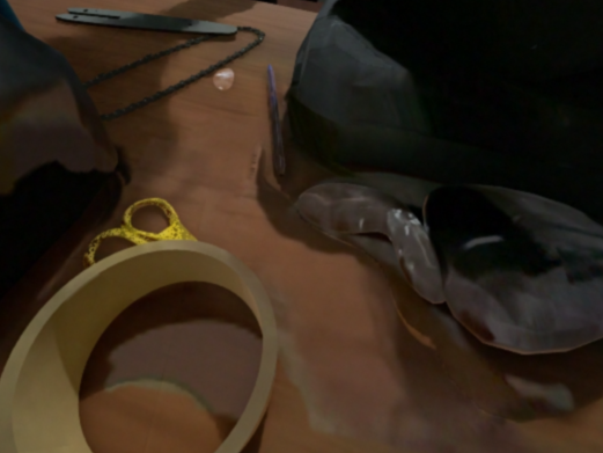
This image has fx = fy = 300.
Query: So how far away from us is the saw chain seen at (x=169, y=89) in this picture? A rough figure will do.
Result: 25 centimetres
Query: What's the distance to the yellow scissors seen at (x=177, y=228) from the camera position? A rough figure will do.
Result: 18 centimetres
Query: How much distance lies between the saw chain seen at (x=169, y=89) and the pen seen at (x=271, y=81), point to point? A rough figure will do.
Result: 9 centimetres
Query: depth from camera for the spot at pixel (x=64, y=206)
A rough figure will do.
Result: 16 centimetres
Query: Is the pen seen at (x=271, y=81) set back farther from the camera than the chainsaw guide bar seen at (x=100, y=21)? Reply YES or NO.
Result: NO
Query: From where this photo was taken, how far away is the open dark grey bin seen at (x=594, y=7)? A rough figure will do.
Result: 13 centimetres
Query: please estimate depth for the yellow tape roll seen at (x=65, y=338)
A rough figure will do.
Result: 13 centimetres
